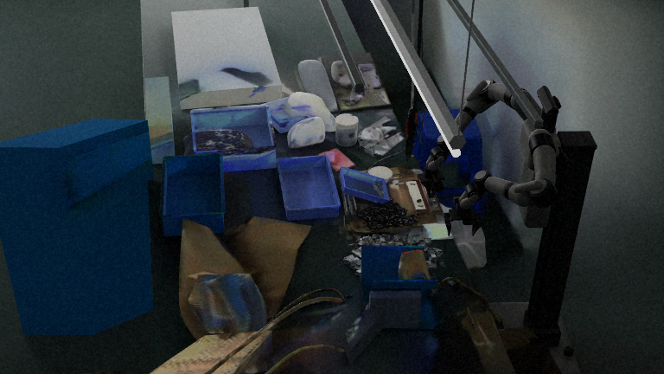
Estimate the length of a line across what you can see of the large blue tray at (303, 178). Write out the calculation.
Real size ≈ 23.8 cm
Opposite edges: (281, 192), (335, 182)
Apparent size = √((335 − 281)² + (192 − 182)²) = 55 px
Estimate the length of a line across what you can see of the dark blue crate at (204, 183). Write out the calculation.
Real size ≈ 26.2 cm
Opposite edges: (160, 196), (224, 193)
Apparent size = √((224 − 160)² + (196 − 193)²) = 64 px
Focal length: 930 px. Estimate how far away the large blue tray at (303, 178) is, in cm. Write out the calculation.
Depth = focal length × real size ÷ apparent size = 930 × 23.8 ÷ 55 = 402.4 cm
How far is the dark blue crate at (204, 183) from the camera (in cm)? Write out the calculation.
Depth = focal length × real size ÷ apparent size = 930 × 26.2 ÷ 64 = 380.7 cm
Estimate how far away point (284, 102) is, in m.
4.611
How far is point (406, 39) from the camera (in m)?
3.072
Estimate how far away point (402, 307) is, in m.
3.310
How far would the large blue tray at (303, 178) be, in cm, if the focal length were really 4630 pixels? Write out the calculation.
Depth = focal length × real size ÷ apparent size = 4630 × 23.8 ÷ 55 = 2003.5 cm
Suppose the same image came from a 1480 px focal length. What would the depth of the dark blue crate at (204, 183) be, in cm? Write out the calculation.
Depth = focal length × real size ÷ apparent size = 1480 × 26.2 ÷ 64 = 605.9 cm
